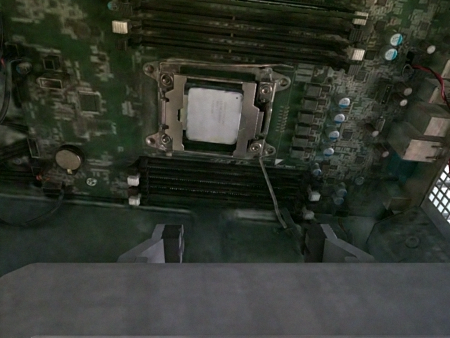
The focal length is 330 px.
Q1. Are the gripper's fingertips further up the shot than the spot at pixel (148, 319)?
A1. Yes.

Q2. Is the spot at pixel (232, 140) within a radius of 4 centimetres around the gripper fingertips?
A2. no

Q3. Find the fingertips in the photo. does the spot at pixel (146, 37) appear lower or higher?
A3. In the photo, the spot at pixel (146, 37) appears higher than the fingertips.

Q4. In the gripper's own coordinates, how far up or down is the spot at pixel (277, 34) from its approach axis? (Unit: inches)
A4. Move 4.2 inches up.

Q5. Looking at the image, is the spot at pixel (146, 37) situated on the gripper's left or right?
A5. Left.

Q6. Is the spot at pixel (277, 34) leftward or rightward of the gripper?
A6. The spot at pixel (277, 34)? right.

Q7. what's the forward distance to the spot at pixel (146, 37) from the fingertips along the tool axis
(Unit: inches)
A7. I'd say 2.6 inches.

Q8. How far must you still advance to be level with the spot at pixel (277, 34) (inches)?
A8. Roughly 2.6 inches.

